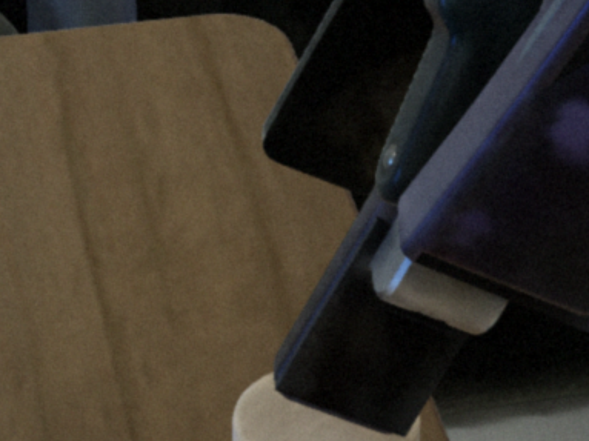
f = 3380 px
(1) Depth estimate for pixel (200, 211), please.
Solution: 73.5 cm
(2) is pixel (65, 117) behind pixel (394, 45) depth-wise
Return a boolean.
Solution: true
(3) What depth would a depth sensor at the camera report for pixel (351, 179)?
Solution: 53.6 cm
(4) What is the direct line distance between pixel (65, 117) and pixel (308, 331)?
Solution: 29.7 cm
